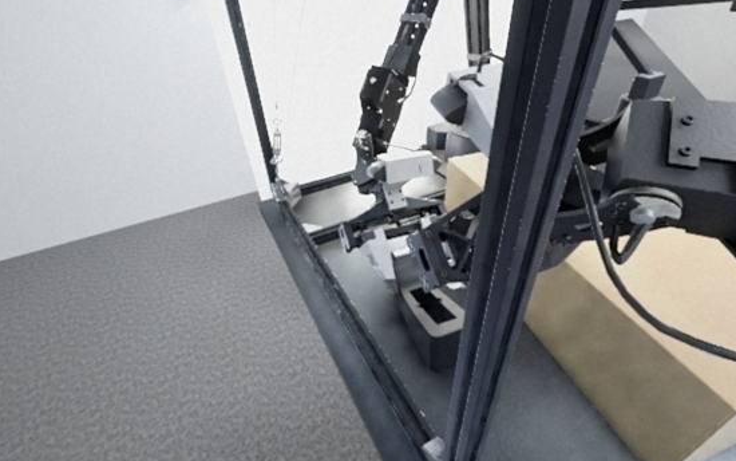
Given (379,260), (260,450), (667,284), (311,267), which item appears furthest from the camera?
(260,450)

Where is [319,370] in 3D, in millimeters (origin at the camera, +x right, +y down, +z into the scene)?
(-167, 486, 1237)

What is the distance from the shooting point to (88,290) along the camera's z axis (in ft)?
5.387

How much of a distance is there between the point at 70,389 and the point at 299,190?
3.925 feet

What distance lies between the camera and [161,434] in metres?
1.106

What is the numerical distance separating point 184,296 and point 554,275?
1575 mm

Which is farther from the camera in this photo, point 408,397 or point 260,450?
point 260,450

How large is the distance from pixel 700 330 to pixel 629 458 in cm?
14.1

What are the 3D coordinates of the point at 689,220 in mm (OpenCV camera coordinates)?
(143, -4, 149)

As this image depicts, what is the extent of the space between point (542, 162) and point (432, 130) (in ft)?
2.437

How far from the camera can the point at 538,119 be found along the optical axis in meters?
0.099

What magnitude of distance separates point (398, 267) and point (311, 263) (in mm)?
155

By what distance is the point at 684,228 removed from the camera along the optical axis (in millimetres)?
155

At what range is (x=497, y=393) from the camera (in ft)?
0.655

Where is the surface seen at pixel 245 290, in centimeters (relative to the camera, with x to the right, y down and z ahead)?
(-53.6, 26.1, 157.5)

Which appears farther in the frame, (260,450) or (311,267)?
(260,450)

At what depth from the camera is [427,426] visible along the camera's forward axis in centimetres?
34.1

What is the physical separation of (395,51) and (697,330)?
0.449 metres

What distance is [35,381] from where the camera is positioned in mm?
1288

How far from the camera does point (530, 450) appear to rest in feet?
1.097

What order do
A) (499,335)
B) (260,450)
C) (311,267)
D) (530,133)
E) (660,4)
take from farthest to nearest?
(260,450), (660,4), (311,267), (499,335), (530,133)

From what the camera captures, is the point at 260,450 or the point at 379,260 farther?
the point at 260,450

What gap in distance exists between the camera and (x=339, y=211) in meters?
0.689
